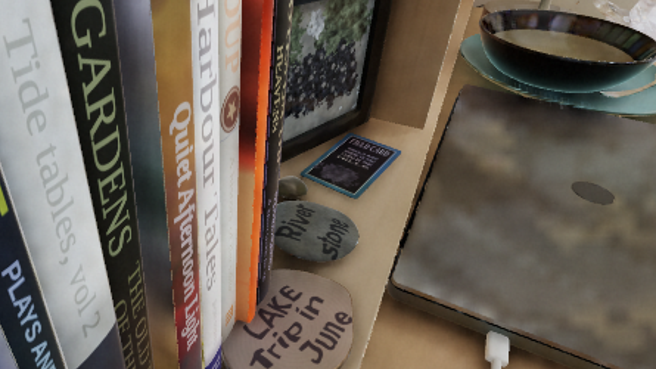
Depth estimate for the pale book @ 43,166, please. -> 85mm
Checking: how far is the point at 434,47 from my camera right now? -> 437mm
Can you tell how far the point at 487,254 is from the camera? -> 337mm
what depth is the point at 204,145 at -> 150mm
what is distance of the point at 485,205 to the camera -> 384mm
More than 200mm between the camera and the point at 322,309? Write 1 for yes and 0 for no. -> 1
